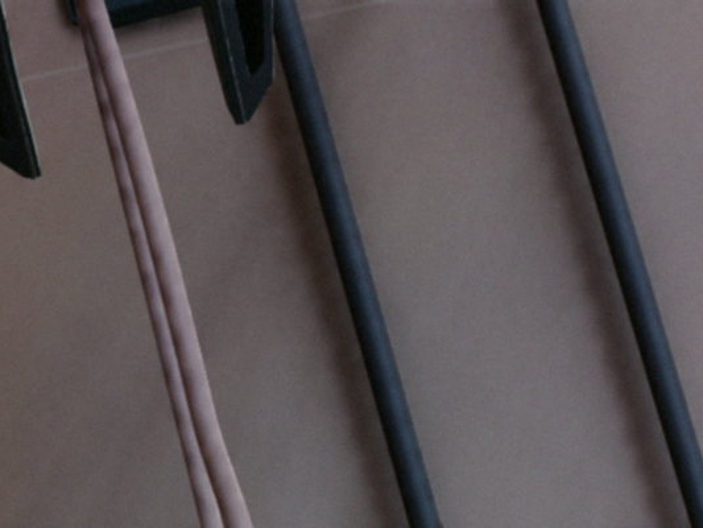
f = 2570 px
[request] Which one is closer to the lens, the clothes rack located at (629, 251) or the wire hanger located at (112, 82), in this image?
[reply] The wire hanger sits closer.
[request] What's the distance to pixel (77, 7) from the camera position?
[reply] The camera is 0.45m from pixel (77, 7).
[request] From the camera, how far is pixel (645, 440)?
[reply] Roughly 1.44m.
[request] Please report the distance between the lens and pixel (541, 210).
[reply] It's roughly 1.46m from the lens.
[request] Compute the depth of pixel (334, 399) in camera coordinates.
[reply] I'd estimate 1.43m.
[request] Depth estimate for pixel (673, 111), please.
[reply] Estimated at 1.48m.
